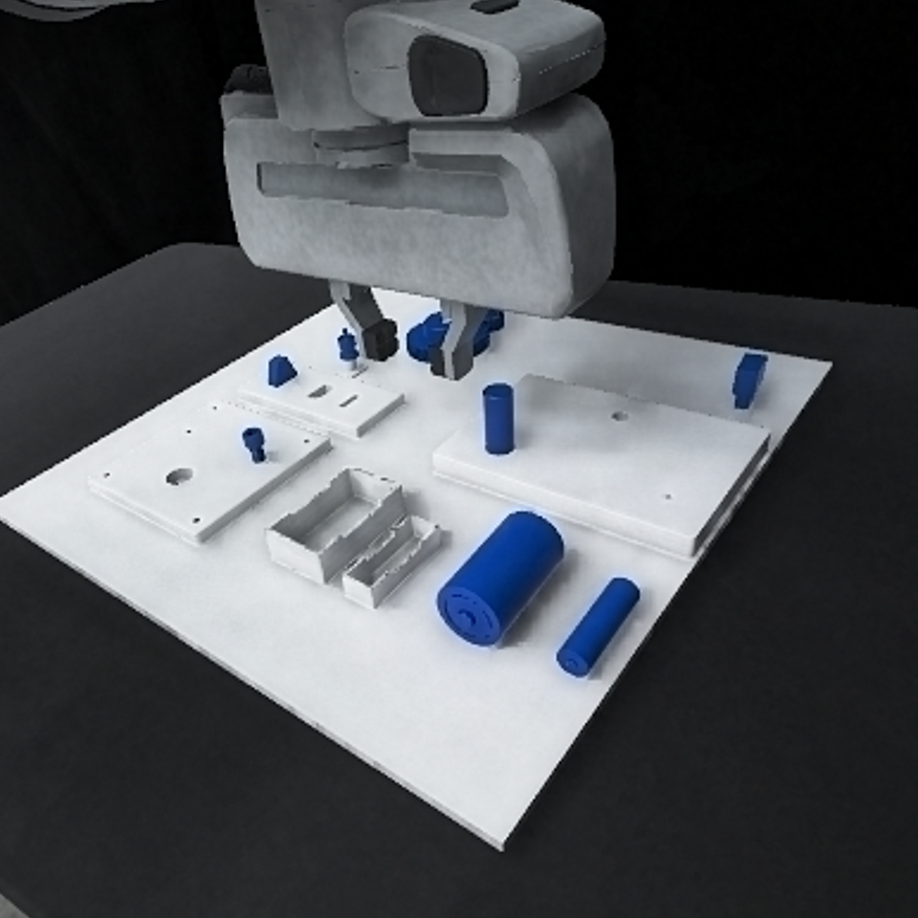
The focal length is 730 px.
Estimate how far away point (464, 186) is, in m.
0.288
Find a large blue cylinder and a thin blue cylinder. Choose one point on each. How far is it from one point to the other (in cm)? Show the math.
Large blue cylinder: at (491, 588), depth ≈ 30.1 cm
Thin blue cylinder: at (579, 652), depth ≈ 29.0 cm
Gap in the image plane ≈ 4.2 cm
Depth gap = 30.1 - 29.0 = 1.1 cm
Distance = sqrt(gap in the image plane^2 + depth gap^2) = sqrt(4.2^2 + 1.1^2) = 4.3 cm
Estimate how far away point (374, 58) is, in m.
0.256
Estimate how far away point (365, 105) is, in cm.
26.8
